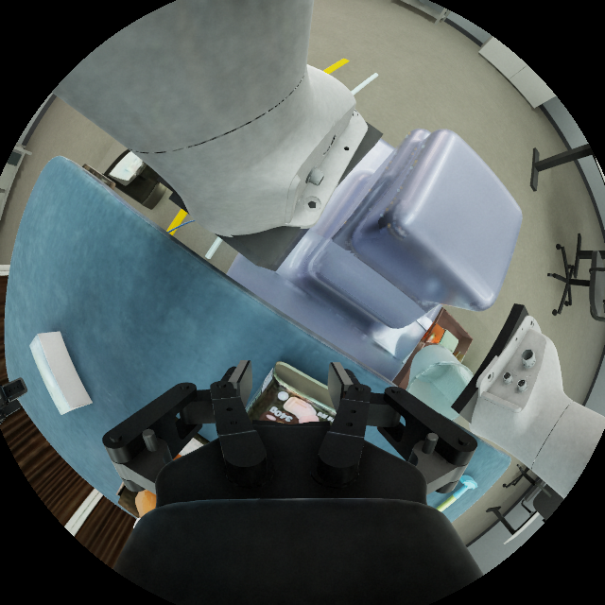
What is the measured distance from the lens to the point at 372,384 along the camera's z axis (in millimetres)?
254

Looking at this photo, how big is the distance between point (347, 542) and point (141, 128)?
0.12 metres

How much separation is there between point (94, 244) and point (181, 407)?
299 mm

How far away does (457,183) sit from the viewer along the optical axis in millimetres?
201

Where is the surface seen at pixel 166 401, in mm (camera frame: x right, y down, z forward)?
(-60, 44, 81)

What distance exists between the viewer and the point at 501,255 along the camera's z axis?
0.704ft

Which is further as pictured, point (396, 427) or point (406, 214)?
point (406, 214)

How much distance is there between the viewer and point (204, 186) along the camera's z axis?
113 mm

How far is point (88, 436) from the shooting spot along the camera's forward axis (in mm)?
245

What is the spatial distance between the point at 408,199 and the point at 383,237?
5.9 centimetres

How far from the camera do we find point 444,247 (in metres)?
0.21

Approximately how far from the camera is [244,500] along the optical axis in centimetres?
2.3

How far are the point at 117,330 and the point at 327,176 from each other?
0.32 m

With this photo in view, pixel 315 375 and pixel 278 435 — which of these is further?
pixel 315 375

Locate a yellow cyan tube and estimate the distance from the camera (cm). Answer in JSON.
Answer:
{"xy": [469, 485], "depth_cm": 28.1}

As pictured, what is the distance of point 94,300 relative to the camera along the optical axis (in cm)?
22.1

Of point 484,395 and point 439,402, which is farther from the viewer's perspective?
point 439,402

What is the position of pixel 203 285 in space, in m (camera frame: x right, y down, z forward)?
(-0.108, -0.019, 0.229)

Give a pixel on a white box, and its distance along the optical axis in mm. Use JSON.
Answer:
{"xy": [64, 373], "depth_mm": 202}
